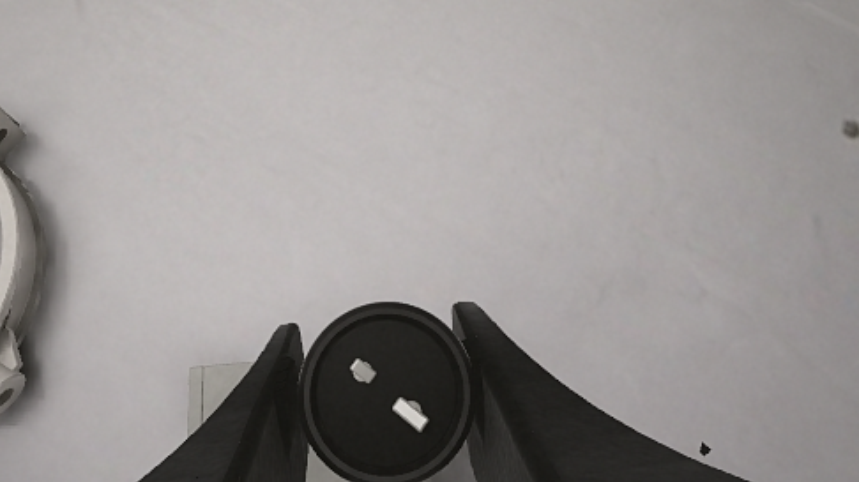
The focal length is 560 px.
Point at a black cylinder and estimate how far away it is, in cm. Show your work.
Location: (395, 378)
Edges: (296, 396), (476, 396)
Span in the image = 476 − 296 = 180 px
True span ≈ 2.8 cm
Distance = focal length × true span / span in the image = 560 × 2.8 / 180 = 8.7 cm
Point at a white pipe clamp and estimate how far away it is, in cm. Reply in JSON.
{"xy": [11, 309], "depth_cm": 18.9}
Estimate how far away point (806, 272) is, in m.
0.23
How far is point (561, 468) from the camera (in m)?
0.06
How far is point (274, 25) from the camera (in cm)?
25.3
